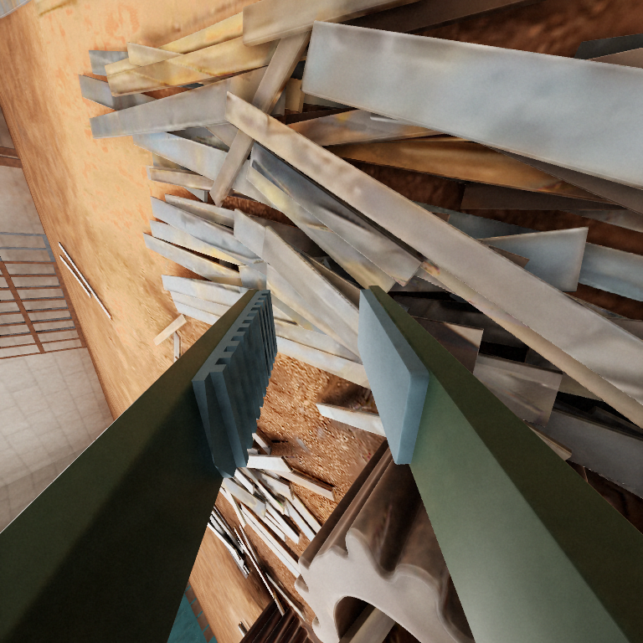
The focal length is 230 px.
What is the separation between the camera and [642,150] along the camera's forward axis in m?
0.090

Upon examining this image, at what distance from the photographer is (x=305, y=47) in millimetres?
165

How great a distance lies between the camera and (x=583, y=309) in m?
0.103

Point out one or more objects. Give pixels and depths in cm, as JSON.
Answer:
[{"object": "blue grey flat bar", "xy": [542, 116], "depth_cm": 10.1}, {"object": "slanting brown bar", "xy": [266, 98], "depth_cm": 18.9}, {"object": "long narrow bar", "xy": [613, 355], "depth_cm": 10.1}]

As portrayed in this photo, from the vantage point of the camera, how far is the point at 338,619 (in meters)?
0.157

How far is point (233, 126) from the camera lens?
235 mm

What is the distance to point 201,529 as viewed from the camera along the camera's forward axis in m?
0.036

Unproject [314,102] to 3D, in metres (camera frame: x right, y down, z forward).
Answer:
(-0.006, -0.182, 0.192)

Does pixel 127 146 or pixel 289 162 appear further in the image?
pixel 127 146

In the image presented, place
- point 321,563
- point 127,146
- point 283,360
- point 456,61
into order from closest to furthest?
point 456,61
point 321,563
point 283,360
point 127,146

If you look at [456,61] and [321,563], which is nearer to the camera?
[456,61]

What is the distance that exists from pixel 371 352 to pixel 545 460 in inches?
1.66

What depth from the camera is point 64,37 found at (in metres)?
0.437

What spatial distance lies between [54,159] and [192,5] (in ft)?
2.841

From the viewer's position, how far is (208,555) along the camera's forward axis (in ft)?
4.029

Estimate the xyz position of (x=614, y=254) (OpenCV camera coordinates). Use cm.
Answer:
(15.6, -3.6, 12.3)

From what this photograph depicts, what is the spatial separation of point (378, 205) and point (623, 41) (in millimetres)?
117

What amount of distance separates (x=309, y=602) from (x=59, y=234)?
62.59 inches
